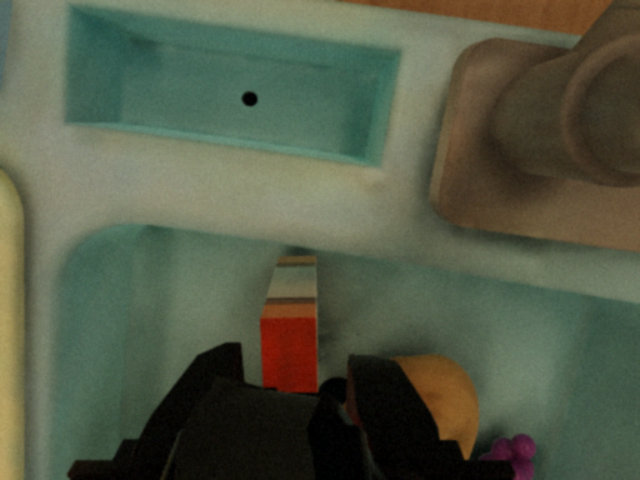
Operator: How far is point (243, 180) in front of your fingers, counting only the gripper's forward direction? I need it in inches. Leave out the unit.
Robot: 0.5
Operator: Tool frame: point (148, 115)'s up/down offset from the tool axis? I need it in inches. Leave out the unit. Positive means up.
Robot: 2.9
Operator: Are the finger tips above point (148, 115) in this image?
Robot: no
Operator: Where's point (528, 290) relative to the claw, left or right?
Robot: right
